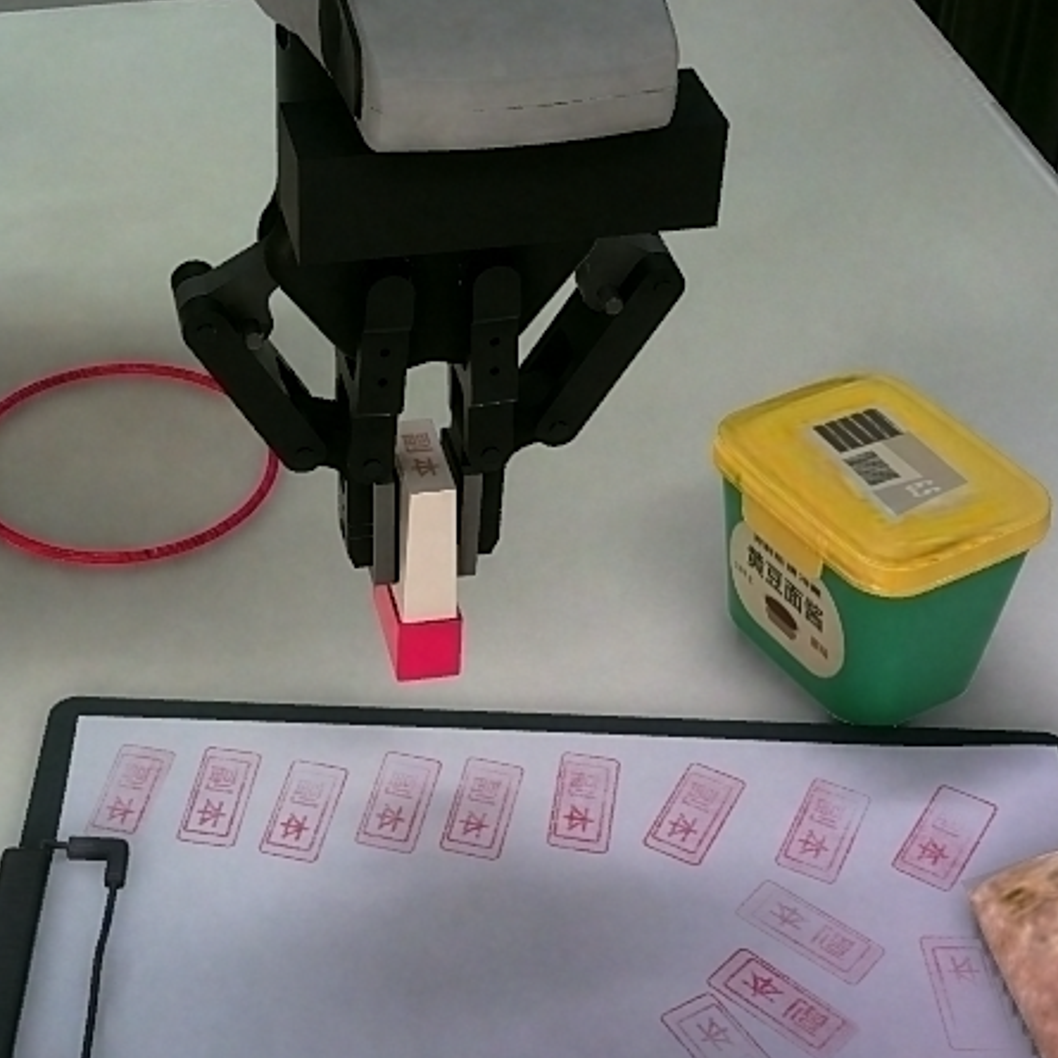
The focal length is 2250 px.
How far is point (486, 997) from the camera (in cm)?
60.9
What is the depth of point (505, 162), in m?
0.461
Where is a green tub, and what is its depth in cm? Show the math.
Position in the image: (807, 626)
Edge pixels: (727, 585), (986, 648)
Size in pixels = sqrt((986 - 727)^2 + (648 - 585)^2) = 267 px
True size ≈ 8.1 cm
Depth = focal length * true size / size in pixels = 2250 * 8.1 / 267 = 68.3 cm
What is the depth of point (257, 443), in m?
0.822
